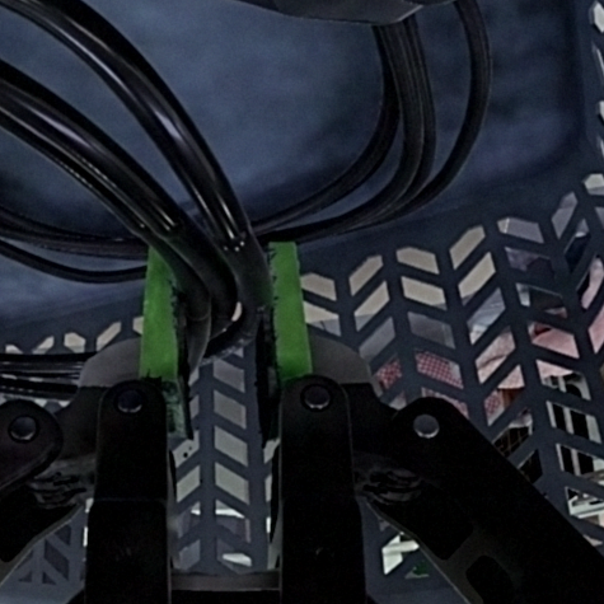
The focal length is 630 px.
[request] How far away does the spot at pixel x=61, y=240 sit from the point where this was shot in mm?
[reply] 183
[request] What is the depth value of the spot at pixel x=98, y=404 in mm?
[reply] 110
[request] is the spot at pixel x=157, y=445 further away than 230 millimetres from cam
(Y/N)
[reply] N.
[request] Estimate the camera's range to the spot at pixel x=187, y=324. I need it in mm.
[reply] 145
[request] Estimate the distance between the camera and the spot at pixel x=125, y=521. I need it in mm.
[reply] 86
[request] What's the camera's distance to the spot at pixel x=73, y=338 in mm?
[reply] 290
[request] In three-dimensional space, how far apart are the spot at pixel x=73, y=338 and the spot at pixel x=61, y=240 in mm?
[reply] 119
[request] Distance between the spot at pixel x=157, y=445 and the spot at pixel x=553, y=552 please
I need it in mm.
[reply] 67
